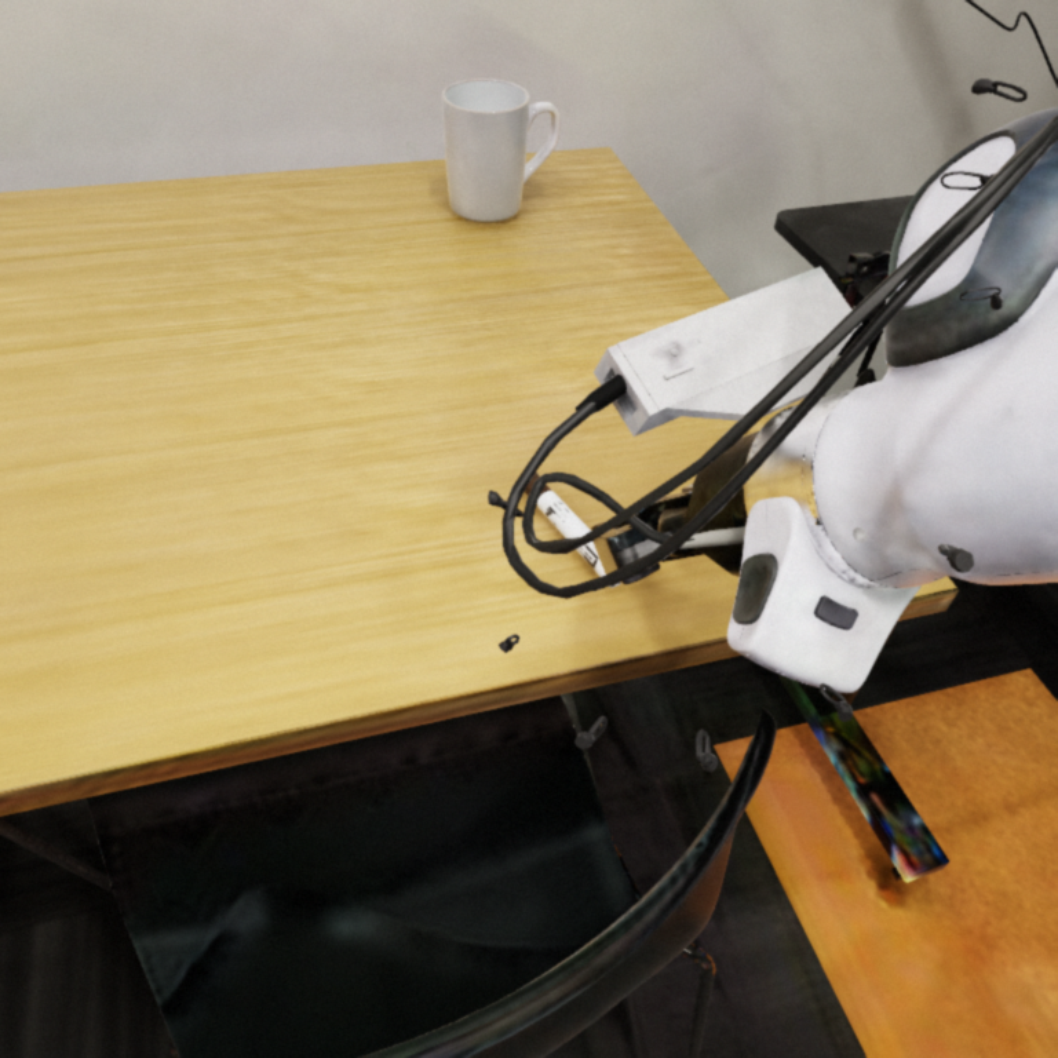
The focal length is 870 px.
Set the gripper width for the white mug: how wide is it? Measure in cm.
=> approximately 12.3 cm
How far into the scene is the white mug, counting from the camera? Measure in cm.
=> approximately 86.5 cm
